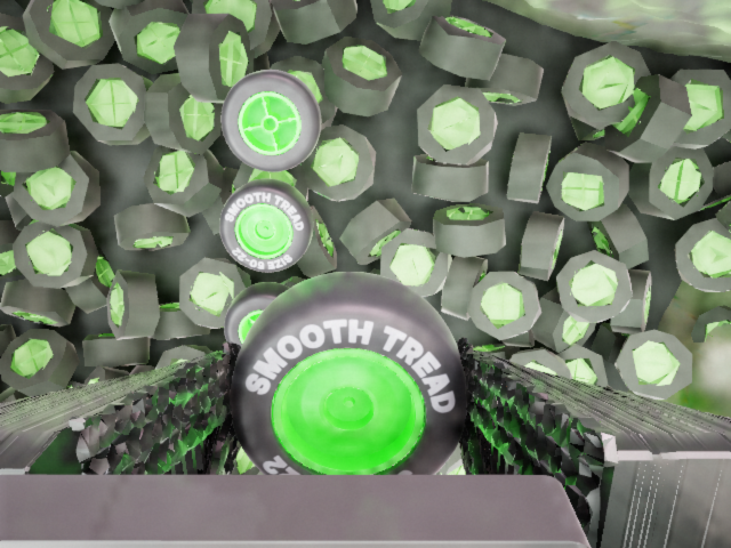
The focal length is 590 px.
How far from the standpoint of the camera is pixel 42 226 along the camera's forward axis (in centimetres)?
38.4

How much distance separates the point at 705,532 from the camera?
2.37 inches

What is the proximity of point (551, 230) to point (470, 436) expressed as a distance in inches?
11.85

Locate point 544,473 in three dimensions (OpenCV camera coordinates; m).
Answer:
(0.022, 0.025, 0.073)

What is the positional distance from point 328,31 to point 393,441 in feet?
0.89

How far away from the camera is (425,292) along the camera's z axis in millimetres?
387

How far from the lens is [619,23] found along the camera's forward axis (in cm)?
32.4

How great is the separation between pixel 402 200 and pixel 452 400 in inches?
12.64

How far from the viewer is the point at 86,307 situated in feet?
1.41

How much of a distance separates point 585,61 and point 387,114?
131mm

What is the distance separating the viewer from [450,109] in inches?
13.60

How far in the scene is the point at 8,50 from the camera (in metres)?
0.34

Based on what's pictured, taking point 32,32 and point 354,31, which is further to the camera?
point 354,31

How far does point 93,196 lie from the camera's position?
14.82 inches

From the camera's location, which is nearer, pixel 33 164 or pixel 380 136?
pixel 33 164

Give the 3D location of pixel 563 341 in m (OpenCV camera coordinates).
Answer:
(0.139, 0.048, 0.411)

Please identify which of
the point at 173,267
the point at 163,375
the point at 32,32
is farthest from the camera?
the point at 173,267
